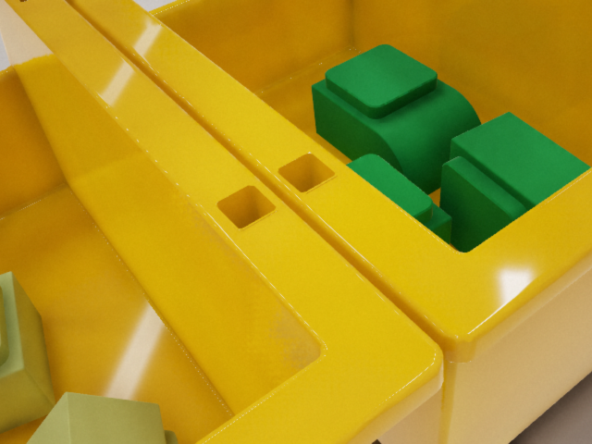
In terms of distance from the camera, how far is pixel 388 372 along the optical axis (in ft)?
0.222

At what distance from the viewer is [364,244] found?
81 millimetres

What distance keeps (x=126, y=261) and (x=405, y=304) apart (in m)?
0.125

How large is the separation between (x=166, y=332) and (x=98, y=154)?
0.183ft

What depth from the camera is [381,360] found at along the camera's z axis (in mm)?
69

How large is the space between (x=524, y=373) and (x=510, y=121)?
73mm

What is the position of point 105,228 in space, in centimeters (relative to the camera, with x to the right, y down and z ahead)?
(-5.4, 0.2, 18.7)

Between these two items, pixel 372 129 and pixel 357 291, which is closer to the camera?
pixel 357 291

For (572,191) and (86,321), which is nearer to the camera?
(572,191)

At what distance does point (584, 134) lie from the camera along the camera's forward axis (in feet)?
0.598

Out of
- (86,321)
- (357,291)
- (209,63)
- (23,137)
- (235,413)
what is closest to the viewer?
(357,291)

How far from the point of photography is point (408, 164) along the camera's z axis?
7.35 inches

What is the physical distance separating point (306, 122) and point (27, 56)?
3.91 inches

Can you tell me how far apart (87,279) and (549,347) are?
12.6 cm

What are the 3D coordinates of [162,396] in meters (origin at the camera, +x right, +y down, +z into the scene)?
(-0.032, 0.042, 0.157)

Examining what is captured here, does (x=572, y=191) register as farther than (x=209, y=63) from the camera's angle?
No

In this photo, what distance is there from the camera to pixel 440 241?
80 mm

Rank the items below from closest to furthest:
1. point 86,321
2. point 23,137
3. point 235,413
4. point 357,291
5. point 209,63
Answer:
point 357,291
point 209,63
point 235,413
point 86,321
point 23,137

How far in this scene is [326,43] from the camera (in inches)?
9.85

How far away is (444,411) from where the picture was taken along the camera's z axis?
0.105 meters

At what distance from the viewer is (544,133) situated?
19.5cm

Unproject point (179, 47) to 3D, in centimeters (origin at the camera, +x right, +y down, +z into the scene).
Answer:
(-2.1, -3.2, 12.0)

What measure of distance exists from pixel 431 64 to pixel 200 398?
0.137 metres
